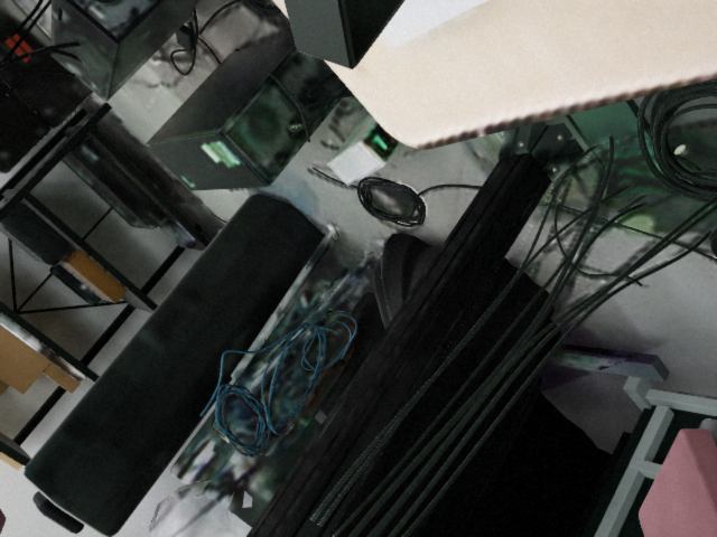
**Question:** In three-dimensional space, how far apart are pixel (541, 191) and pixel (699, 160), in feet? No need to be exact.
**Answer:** 1

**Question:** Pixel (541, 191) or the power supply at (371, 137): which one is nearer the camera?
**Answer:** pixel (541, 191)

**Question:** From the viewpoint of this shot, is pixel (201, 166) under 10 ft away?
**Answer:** yes

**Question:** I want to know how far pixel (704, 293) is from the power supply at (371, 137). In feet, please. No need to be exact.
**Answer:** 3

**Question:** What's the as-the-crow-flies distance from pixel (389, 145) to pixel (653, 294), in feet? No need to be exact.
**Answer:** 2

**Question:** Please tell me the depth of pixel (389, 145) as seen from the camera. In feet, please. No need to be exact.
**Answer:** 5

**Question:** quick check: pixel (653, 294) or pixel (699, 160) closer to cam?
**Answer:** pixel (699, 160)

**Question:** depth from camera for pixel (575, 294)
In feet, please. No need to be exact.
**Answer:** 6

